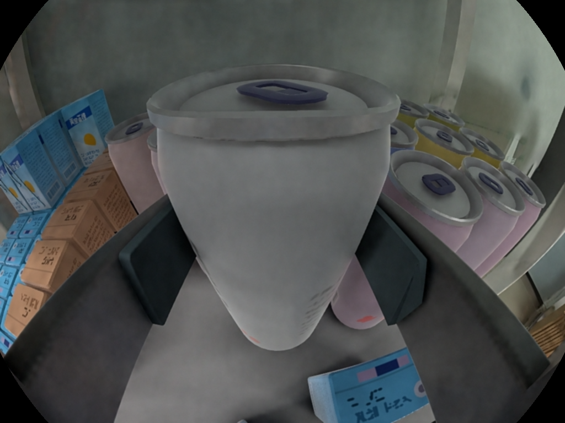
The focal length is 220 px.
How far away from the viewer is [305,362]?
0.15 m

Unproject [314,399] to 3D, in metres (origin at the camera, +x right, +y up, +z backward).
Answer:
(0.022, -0.128, -0.109)

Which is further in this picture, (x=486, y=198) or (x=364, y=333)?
(x=364, y=333)

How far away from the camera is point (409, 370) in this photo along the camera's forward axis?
7.1 cm

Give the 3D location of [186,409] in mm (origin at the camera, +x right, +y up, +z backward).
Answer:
(-77, -158, -109)

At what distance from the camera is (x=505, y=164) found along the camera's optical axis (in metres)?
0.11

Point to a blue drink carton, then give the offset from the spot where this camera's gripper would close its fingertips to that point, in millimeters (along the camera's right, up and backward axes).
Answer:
(41, 172), offset (-256, 42, -49)

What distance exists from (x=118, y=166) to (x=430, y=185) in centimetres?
19.0

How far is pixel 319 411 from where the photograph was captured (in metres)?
0.10

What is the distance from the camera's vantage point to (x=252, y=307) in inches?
2.26

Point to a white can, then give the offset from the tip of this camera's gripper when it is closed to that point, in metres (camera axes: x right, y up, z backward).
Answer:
(286, 228), offset (0.003, -0.002, 0.044)

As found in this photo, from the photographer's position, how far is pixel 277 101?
0.03 metres

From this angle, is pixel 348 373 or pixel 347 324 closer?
pixel 348 373

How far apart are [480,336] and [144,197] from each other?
190 mm

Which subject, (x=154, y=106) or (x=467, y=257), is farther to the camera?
(x=467, y=257)

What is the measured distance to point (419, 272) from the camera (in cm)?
3.4

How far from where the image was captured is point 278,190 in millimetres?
28

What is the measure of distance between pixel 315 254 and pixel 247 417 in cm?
16.9

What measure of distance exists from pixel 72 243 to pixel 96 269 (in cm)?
14.1
